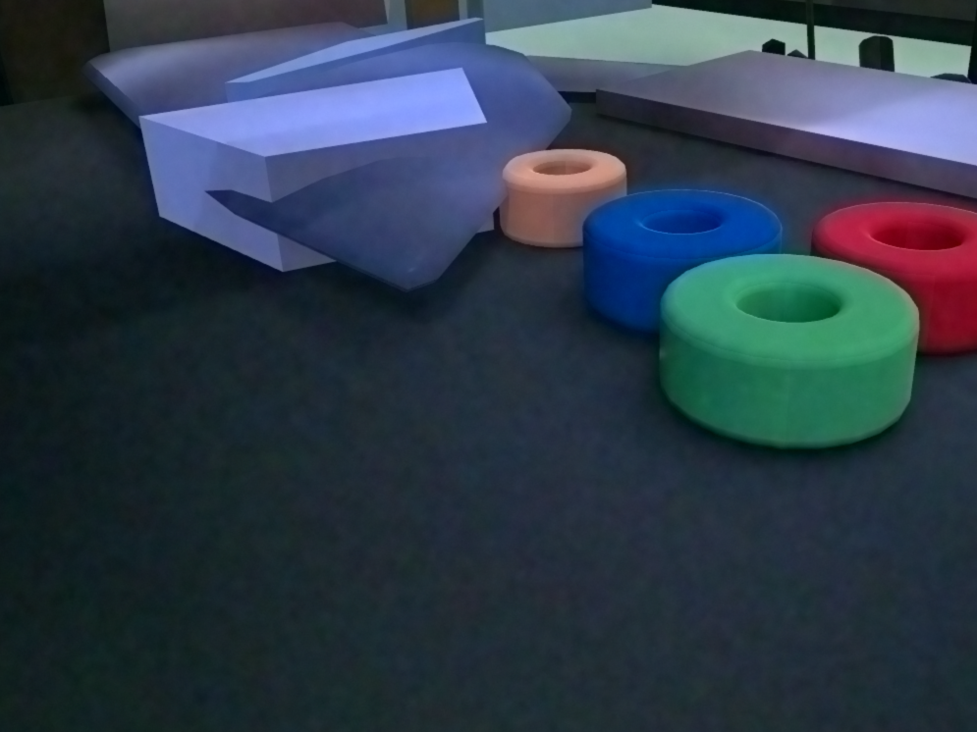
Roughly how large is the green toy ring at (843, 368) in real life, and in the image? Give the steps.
True span ≈ 3.6 cm
Edges: (660, 349), (916, 353)
Span in pixels = sqrt((916 - 660)^2 + (353 - 349)^2) = 256 px
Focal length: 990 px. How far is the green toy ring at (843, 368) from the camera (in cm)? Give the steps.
Distance from the camera = focal length * true span / span in pixels = 990 * 3.6 / 256 = 13.9 cm
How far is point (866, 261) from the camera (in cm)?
16.0
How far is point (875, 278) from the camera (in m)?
0.152
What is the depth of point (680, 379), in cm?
14.3
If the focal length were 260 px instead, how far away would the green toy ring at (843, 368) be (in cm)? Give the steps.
Distance from the camera = focal length * true span / span in pixels = 260 * 3.6 / 256 = 3.7 cm
